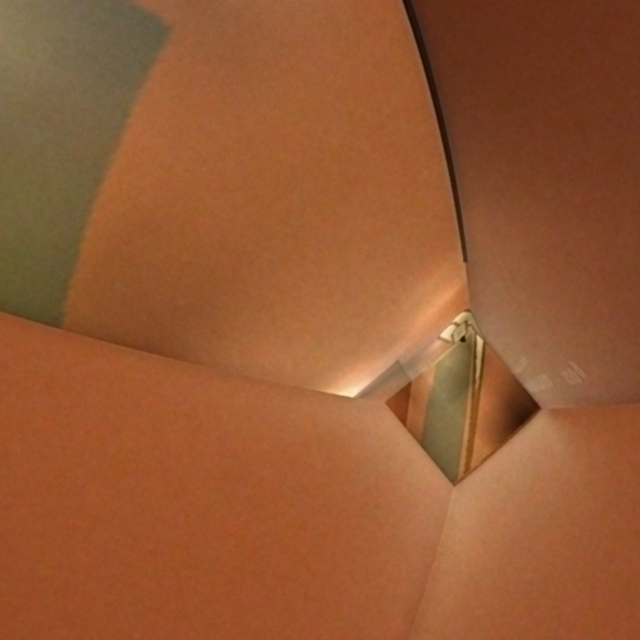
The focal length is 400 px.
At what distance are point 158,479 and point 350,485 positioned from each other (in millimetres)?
50

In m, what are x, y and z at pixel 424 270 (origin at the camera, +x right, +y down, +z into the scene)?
(0.025, -0.012, 0.091)

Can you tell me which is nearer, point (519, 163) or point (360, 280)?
point (519, 163)

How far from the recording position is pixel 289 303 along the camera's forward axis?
67 mm

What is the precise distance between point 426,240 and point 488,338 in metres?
0.096

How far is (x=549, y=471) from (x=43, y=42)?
10.6 cm

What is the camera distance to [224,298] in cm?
5.6

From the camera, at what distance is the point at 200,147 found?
3.5 cm

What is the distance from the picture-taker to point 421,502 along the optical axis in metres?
0.109

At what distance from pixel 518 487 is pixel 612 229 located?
73mm

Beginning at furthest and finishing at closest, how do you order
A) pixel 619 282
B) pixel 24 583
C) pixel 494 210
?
1. pixel 494 210
2. pixel 619 282
3. pixel 24 583

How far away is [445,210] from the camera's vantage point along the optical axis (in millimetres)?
75

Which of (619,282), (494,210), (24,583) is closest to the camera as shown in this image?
(24,583)

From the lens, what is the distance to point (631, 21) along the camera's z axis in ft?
0.050

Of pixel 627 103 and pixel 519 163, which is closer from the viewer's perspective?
pixel 627 103

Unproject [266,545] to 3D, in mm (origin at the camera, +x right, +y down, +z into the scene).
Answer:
(-6, 27, 43)

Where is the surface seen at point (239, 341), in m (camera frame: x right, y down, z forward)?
(-0.014, 0.004, 0.067)

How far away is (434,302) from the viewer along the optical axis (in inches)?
4.49

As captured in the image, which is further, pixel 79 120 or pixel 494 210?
pixel 494 210

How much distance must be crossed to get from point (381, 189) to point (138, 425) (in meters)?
0.047

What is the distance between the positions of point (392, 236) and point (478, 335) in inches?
4.92

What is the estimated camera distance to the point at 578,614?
2.5 cm

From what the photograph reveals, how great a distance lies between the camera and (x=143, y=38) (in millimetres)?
23
